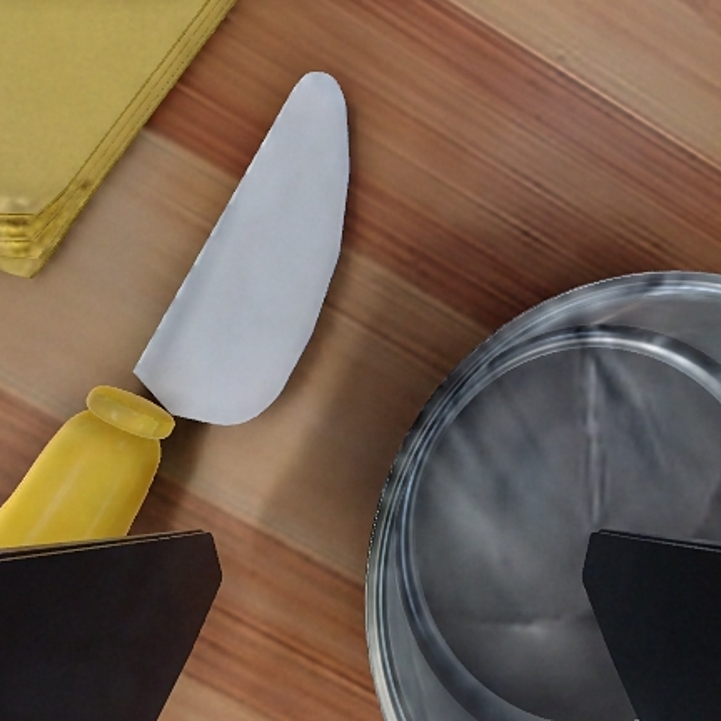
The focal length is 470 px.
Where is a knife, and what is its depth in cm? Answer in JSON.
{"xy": [299, 172], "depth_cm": 9.6}
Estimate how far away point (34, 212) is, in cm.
9.1
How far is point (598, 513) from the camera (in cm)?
10.2
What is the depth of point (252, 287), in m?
0.092
